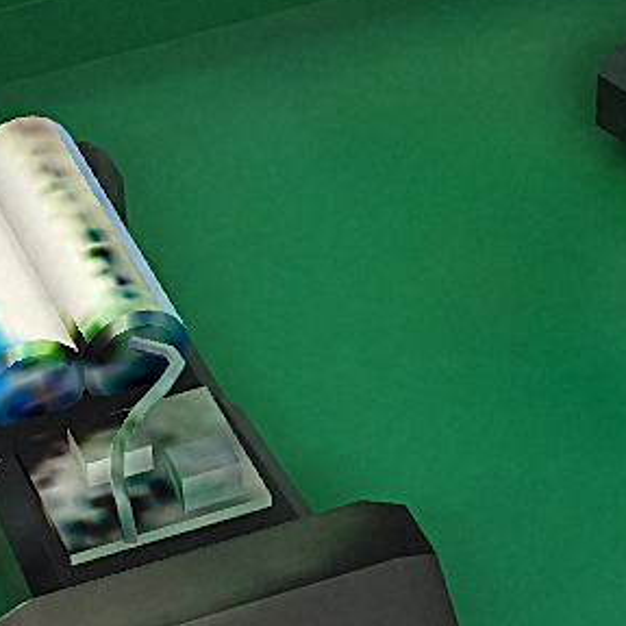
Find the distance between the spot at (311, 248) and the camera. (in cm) 61.3cm
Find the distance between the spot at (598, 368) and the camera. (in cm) 58.2cm
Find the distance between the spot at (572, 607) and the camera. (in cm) 53.4cm
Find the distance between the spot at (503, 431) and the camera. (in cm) 56.9cm
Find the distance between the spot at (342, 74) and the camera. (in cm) 65.8cm
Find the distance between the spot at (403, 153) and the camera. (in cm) 63.6cm
